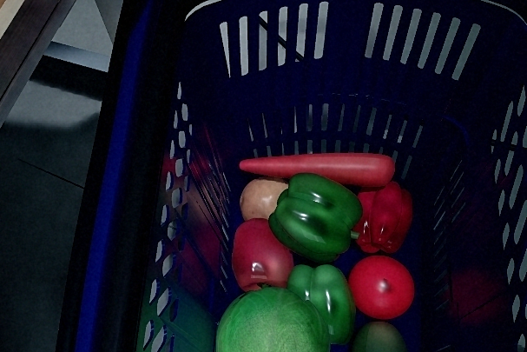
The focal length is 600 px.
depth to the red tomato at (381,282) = 61.6cm.
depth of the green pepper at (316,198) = 60.6cm.
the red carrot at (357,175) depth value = 62.7cm.
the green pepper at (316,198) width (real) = 9.3cm.
